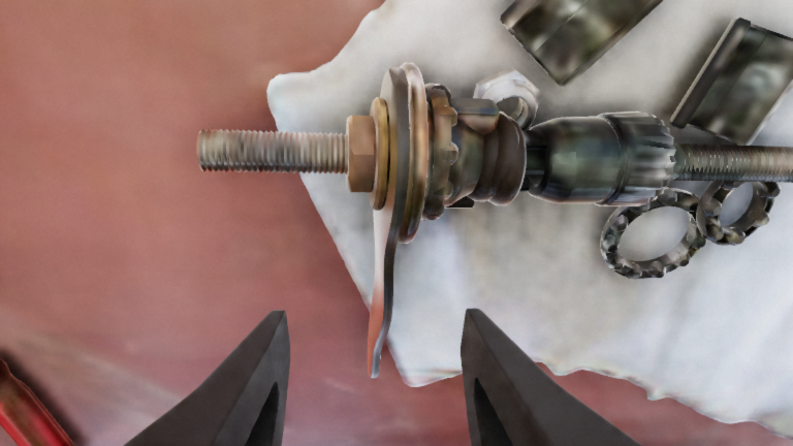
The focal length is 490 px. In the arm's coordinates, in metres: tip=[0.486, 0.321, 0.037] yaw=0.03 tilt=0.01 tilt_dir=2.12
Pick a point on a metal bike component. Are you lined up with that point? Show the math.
Metal bike component: pixel (390, 134)
Where the gripper would land: (376, 249)
Gap right in the image ≈ 0.002 m
Gap up in the image ≈ 0.041 m
Image right, in the arm's axes = (cos(yaw), sin(yaw)) = (cos(0.03), sin(0.03)) = (1.000, 0.030)
Image up, in the arm's axes = (-sin(yaw), cos(yaw)) = (-0.030, 1.000)
Move = gap right * image right + gap up * image up = 0.002 * (1.000, 0.030) + 0.041 * (-0.030, 1.000) = (0.001, 0.041) m
New position = tip + move = (0.486, 0.321) + (0.001, 0.041) = (0.487, 0.362) m
Length of the move = sqrt(0.001^2 + 0.041^2) = 0.041 m
Lined up (within 0.02 m)? 0.041 >= 0.02, so no
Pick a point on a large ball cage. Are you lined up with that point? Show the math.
Large ball cage: pixel (689, 204)
Where the gripper would land: (376, 249)
Gap right in the image ≈ 0.090 m
Gap up in the image ≈ 0.010 m
Image right, in the arm's axes = (cos(yaw), sin(yaw)) = (cos(0.03), sin(0.03)) = (1.000, 0.030)
Image up, in the arm's axes = (-sin(yaw), cos(yaw)) = (-0.030, 1.000)
Move = gap right * image right + gap up * image up = 0.090 * (1.000, 0.030) + 0.010 * (-0.030, 1.000) = (0.090, 0.013) m
New position = tip + move = (0.486, 0.321) + (0.090, 0.013) = (0.576, 0.334) m
Length of the move = sqrt(0.090^2 + 0.013^2) = 0.091 m
Lined up (within 0.02 m)? 0.091 >= 0.02, so no
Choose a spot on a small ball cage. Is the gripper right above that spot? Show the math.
Small ball cage: pixel (759, 212)
Where the gripper would land: (376, 249)
Gap right in the image ≈ 0.112 m
Gap up in the image ≈ 0.009 m
Image right, in the arm's axes = (cos(yaw), sin(yaw)) = (cos(0.03), sin(0.03)) = (1.000, 0.030)
Image up, in the arm's axes = (-sin(yaw), cos(yaw)) = (-0.030, 1.000)
Move = gap right * image right + gap up * image up = 0.112 * (1.000, 0.030) + 0.009 * (-0.030, 1.000) = (0.112, 0.012) m
New position = tip + move = (0.486, 0.321) + (0.112, 0.012) = (0.598, 0.333) m
Length of the move = sqrt(0.112^2 + 0.012^2) = 0.113 m
Lined up (within 0.02 m)? 0.113 >= 0.02, so no
